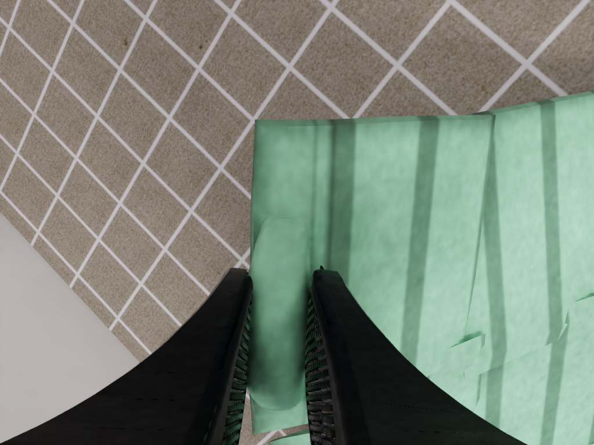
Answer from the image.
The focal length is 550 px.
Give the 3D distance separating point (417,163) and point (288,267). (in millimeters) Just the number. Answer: 57
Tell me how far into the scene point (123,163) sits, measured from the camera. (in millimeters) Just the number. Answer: 377
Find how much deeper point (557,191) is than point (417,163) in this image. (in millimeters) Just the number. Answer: 33
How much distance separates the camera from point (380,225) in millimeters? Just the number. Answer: 144
